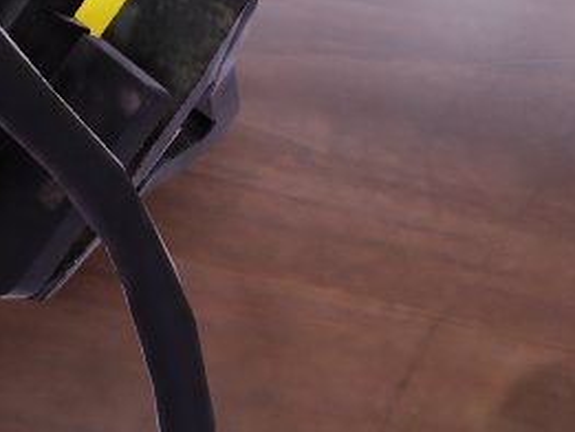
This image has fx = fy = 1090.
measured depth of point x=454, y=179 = 31.5 cm
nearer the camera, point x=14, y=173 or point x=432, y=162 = point x=14, y=173
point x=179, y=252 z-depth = 30.4 cm
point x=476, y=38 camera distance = 32.6 cm
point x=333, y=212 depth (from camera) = 31.0 cm
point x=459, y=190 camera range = 31.4 cm
